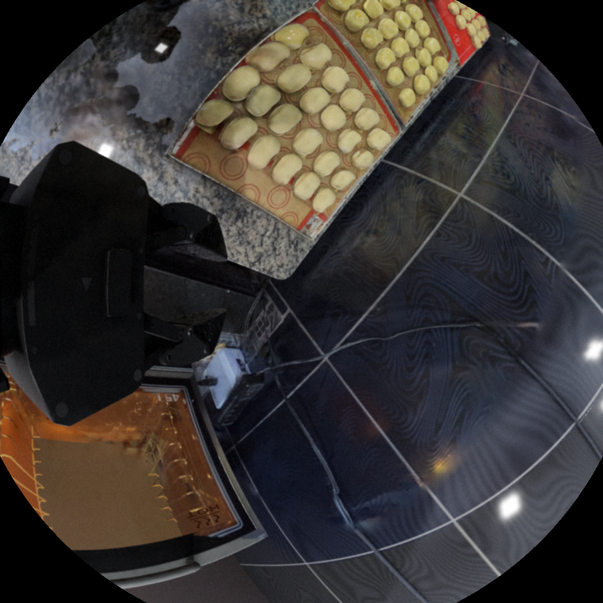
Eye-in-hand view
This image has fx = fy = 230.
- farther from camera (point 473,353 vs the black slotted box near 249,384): black slotted box near 249,384
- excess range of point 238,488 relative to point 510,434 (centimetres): 9.4
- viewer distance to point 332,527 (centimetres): 36.1
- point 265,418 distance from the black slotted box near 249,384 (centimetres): 13.0
